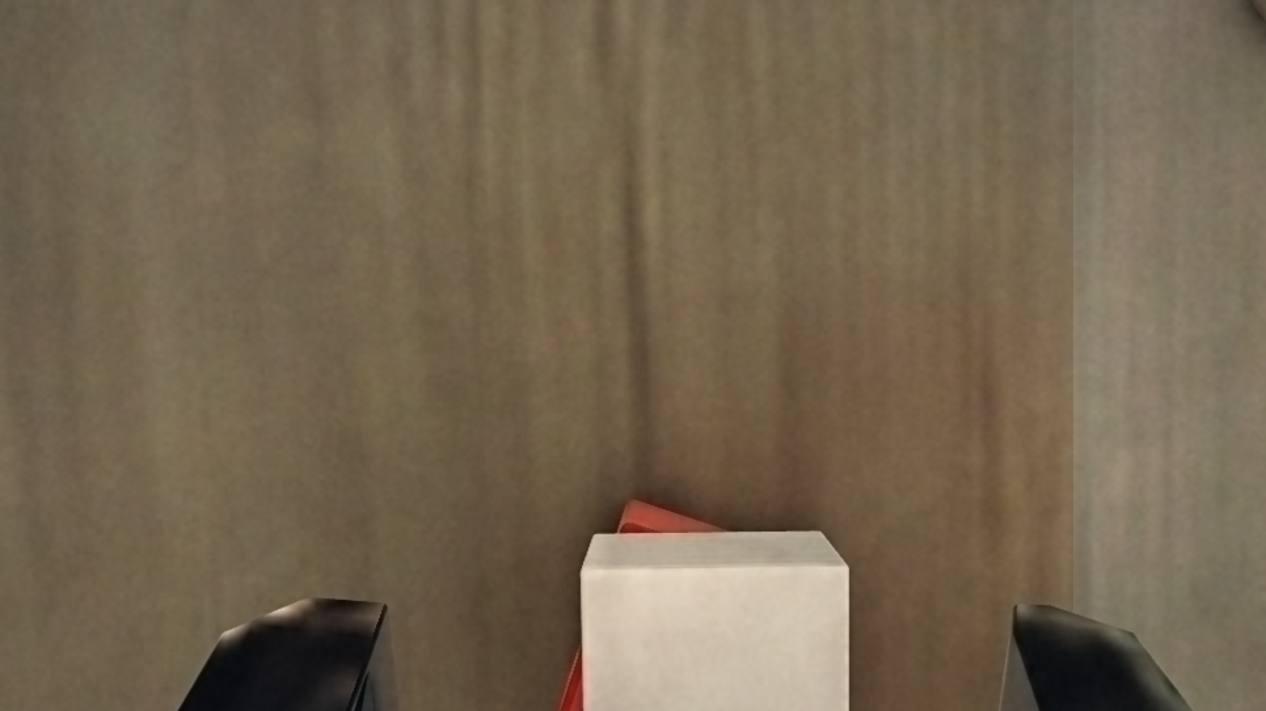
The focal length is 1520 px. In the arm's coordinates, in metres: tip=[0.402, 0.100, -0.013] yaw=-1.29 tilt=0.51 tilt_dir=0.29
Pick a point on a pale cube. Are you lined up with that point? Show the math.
Pale cube: at (710, 693)
Going straight down, the gripper lands at: (688, 631)
Offset right in the picture: about 0.003 m
Offset up in the picture: about -0.007 m
Picture right, in the arm's axes = (cos(yaw), sin(yaw)) = (cos(-1.29), sin(-1.29)) = (0.277, -0.961)
Picture up, in the arm's axes = (-sin(yaw), cos(yaw)) = (0.961, 0.277)
Move = offset right * picture right + offset up * picture up = 0.003 * (0.277, -0.961) + (-0.007) * (0.961, 0.277) = (-0.006, -0.005) m
Target = tip + move = (0.402, 0.100) + (-0.006, -0.005) = (0.396, 0.095) m
Length of the move = sqrt((-0.006)^2 + (-0.005)^2) = 0.008 m
Lined up (within 0.02 m)? 0.008 < 0.02, so yes
